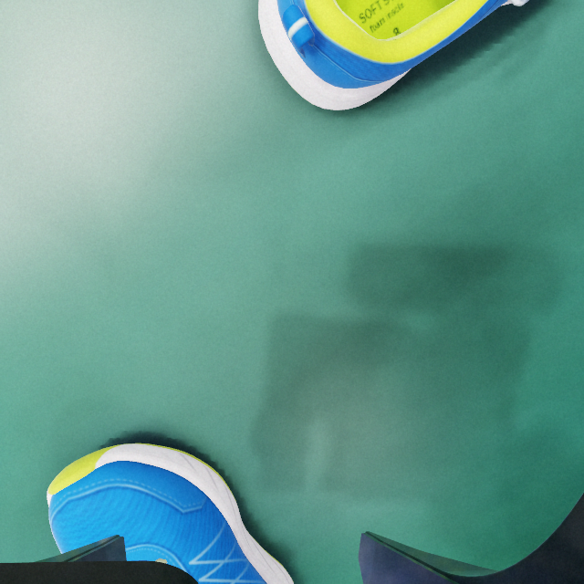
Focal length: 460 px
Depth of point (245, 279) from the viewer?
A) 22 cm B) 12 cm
A) 22 cm

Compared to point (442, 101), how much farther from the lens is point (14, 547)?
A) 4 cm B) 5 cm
B) 5 cm

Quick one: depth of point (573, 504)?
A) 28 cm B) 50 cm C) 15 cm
A) 28 cm

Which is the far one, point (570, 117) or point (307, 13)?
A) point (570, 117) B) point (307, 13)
A) point (570, 117)

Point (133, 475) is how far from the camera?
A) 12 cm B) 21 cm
B) 21 cm

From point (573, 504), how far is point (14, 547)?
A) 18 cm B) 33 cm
B) 33 cm

